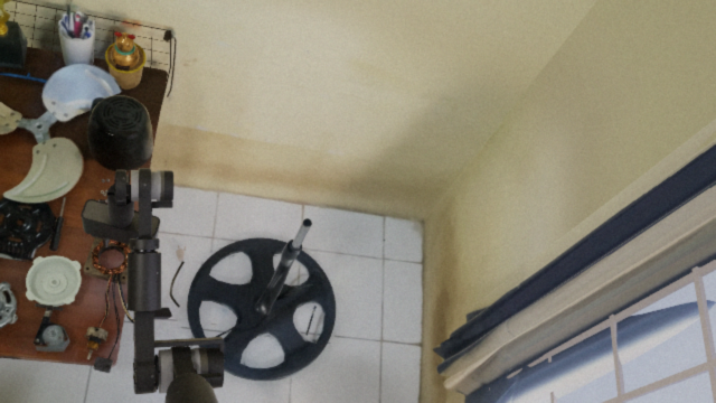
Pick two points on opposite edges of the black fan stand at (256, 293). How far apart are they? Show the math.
Actual span: about 48.2 cm
Edges: (239, 240), (284, 378)
Apparent span = sqrt((284 - 239)^2 + (378 - 240)^2) = 145 px
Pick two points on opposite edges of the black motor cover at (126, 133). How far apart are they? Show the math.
Actual span: about 14.1 cm
Edges: (87, 133), (151, 133)
Apparent span = 151 - 87 = 64 px
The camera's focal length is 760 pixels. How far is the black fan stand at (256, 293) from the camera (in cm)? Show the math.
Distance = focal length * actual span / apparent span = 760 * 48.2 / 145 = 252.6 cm
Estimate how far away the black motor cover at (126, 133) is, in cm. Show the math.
Distance = focal length * actual span / apparent span = 760 * 14.1 / 64 = 167.4 cm
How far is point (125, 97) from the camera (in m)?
1.719
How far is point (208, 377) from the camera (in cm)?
135.3
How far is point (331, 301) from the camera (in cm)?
253.4
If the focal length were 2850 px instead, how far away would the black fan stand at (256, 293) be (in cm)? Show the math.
Distance = focal length * actual span / apparent span = 2850 * 48.2 / 145 = 947.4 cm
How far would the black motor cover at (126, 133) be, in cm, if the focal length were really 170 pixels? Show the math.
Distance = focal length * actual span / apparent span = 170 * 14.1 / 64 = 37.5 cm
